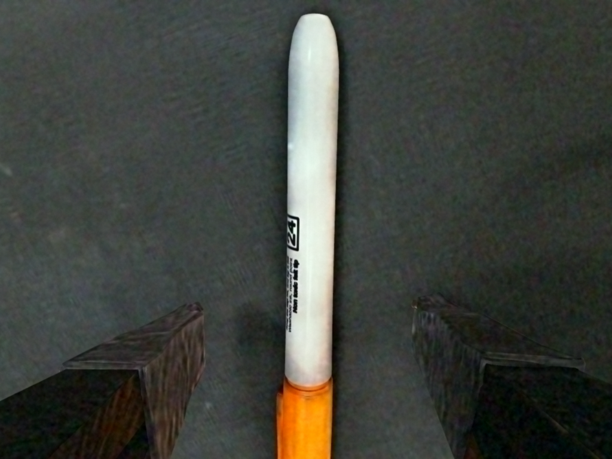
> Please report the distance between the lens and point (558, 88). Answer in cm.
approx. 10 cm
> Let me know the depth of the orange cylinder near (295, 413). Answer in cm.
approx. 11 cm
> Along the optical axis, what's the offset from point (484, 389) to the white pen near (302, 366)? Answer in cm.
approx. 4 cm
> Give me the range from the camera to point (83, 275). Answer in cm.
approx. 11 cm
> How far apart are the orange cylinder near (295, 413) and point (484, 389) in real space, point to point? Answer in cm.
approx. 6 cm
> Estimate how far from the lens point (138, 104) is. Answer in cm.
approx. 10 cm
